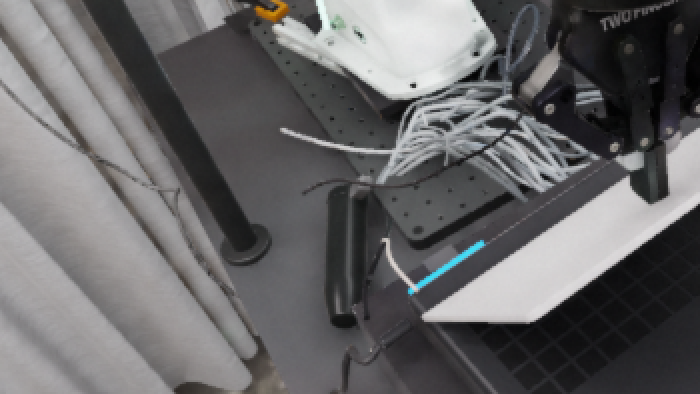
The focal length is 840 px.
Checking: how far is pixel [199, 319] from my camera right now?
About 159 centimeters.
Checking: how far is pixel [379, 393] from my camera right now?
About 72 centimeters.
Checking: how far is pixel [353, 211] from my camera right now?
About 82 centimeters.
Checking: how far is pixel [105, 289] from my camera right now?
About 158 centimeters.
